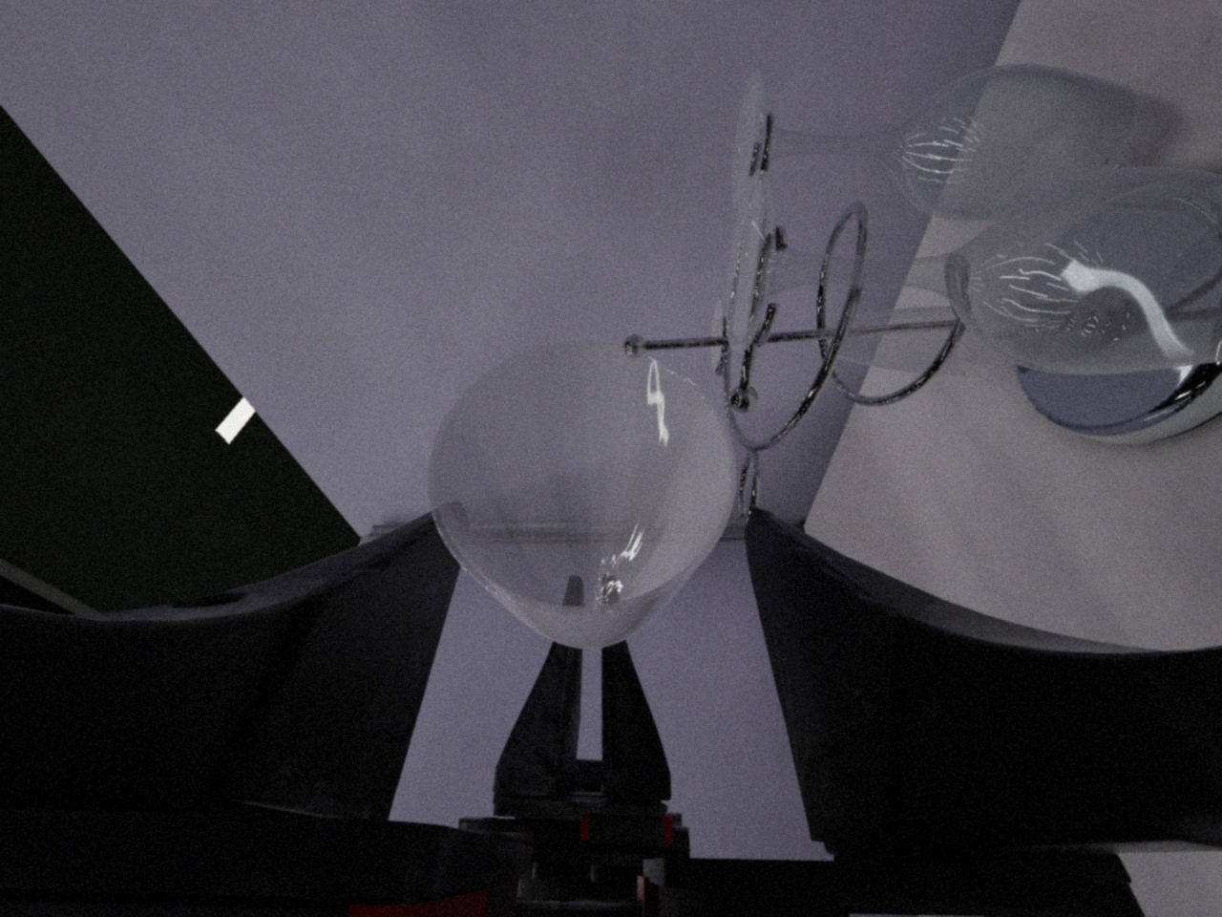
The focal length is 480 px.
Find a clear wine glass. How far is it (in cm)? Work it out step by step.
Position in the image: (1075, 123)
Opposite edges: (943, 89), (978, 220)
Apparent span = √((978 - 943)² + (220 - 89)²) = 136 px
Physical span ≈ 7.5 cm
Depth = focal length · physical span / apparent span = 480 · 7.5 / 136 = 26.5 cm
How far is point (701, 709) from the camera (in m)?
0.770
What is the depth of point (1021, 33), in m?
0.375
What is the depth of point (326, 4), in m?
0.410
